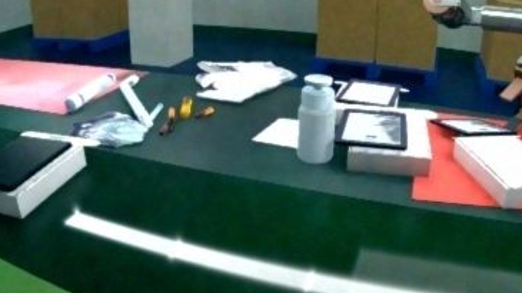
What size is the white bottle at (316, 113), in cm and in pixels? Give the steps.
True span ≈ 13.8 cm
Endpoints: (313, 162), (319, 74)
Apparent span = √((319 - 313)² + (162 - 74)²) = 88 px
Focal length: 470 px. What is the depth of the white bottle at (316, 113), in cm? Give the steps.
Depth = focal length × true span / apparent span = 470 × 13.8 / 88 = 73.7 cm
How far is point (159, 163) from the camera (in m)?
0.71
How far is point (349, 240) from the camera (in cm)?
55.0
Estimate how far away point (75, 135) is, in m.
0.77
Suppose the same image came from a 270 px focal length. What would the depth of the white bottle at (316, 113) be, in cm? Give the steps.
Depth = focal length × true span / apparent span = 270 × 13.8 / 88 = 42.3 cm
